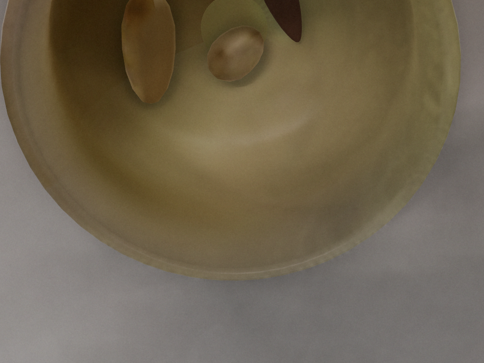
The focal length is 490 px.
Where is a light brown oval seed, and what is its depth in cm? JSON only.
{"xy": [231, 51], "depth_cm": 11.1}
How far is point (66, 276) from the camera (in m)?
0.165
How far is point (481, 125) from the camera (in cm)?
13.9
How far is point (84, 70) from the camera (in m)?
0.110
